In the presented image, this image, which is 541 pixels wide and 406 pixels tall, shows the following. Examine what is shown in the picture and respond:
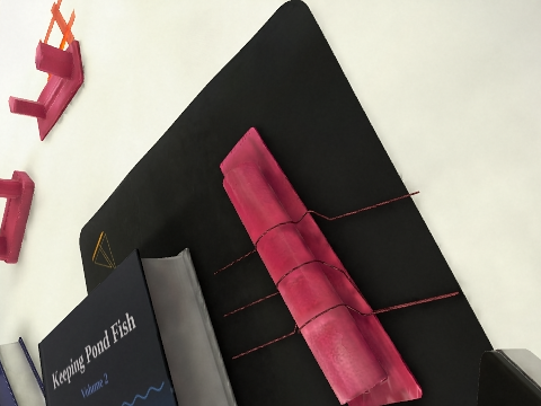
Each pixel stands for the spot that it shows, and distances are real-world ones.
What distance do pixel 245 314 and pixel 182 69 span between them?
22.4cm

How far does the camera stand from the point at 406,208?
0.204 metres

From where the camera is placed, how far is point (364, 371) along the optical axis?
18.9 cm

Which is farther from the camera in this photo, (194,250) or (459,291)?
(194,250)

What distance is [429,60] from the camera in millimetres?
203

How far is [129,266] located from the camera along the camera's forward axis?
29.3 cm

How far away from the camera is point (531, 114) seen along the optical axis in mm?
171

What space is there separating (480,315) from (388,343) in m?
0.048

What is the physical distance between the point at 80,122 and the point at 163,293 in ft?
1.001

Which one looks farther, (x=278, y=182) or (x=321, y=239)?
(x=278, y=182)

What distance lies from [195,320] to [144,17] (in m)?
0.311

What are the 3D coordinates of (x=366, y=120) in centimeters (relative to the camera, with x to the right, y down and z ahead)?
(5.6, -4.8, 22.3)

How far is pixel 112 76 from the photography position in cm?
44.5

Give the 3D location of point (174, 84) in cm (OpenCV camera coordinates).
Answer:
(-8.9, -11.0, 36.2)

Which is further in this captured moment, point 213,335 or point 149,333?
point 213,335

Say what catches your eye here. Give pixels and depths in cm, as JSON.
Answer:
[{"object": "pink bracket", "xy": [60, 64], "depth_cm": 49.6}, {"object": "pink half tube", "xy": [367, 368], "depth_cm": 19.0}]

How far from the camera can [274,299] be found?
26.0 cm

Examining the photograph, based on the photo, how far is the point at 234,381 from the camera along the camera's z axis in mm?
280
